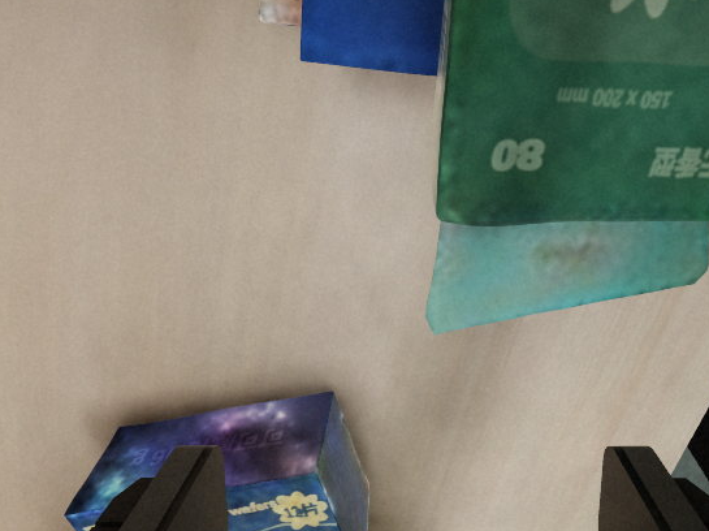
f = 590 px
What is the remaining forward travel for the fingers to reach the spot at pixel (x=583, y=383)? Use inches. Roughly 8.7 in
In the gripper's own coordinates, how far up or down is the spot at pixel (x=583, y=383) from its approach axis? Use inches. 3.8 in down
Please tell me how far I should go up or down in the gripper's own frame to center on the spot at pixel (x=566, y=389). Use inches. 4.0 in down
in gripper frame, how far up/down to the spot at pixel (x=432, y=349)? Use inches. 2.7 in down
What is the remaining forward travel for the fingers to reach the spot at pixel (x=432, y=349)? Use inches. Roughly 8.2 in
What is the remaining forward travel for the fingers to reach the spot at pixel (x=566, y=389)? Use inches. Roughly 8.7 in
